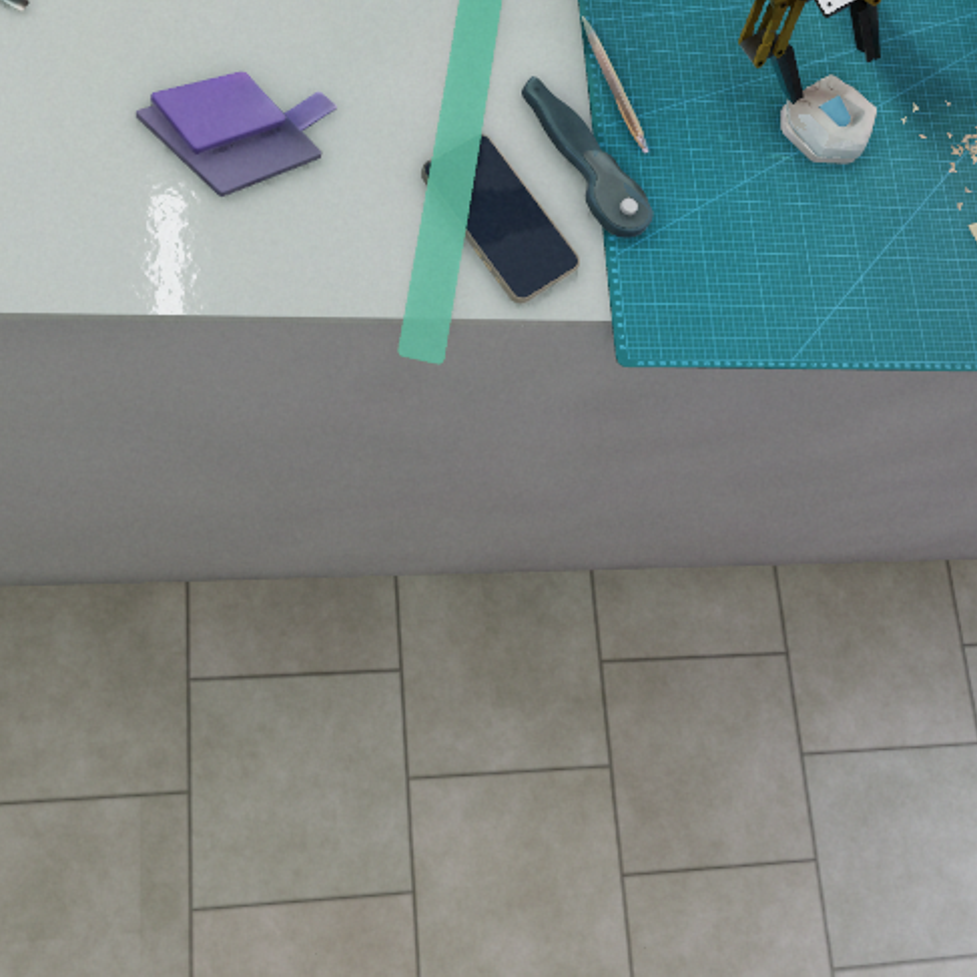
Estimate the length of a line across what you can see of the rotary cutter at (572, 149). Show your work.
True size ~ 17.0 cm
Endpoints: (521, 90), (643, 232)
Apparent size = sqrt((643 - 521)**2 + (232 - 90)**2) = 187 px
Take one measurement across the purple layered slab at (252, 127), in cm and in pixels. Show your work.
True size ~ 14.8 cm
Endpoints: (170, 148), (336, 107)
Apparent size = sqrt((336 - 170)**2 + (148 - 107)**2) = 171 px
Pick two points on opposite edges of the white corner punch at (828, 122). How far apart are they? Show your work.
True size ~ 7.5 cm
Endpoints: (800, 151), (858, 93)
Apparent size = sqrt((858 - 800)**2 + (151 - 93)**2) = 82 px
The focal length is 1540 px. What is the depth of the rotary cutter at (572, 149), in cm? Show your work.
Distance from the camera = focal length * true size / apparent size = 1540 * 17.0 / 187 = 140.0 cm
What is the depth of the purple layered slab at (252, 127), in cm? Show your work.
Distance from the camera = focal length * true size / apparent size = 1540 * 14.8 / 171 = 133.3 cm
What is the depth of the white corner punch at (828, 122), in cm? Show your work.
Distance from the camera = focal length * true size / apparent size = 1540 * 7.5 / 82 = 140.9 cm
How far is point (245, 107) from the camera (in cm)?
128.0
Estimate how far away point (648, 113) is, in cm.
139.7
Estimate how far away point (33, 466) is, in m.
1.600
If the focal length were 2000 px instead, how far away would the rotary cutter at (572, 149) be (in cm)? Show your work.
Distance from the camera = focal length * true size / apparent size = 2000 * 17.0 / 187 = 181.8 cm
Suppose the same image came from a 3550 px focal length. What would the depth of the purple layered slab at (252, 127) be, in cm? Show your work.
Distance from the camera = focal length * true size / apparent size = 3550 * 14.8 / 171 = 307.3 cm
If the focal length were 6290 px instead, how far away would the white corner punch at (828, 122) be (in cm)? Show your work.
Distance from the camera = focal length * true size / apparent size = 6290 * 7.5 / 82 = 575.3 cm
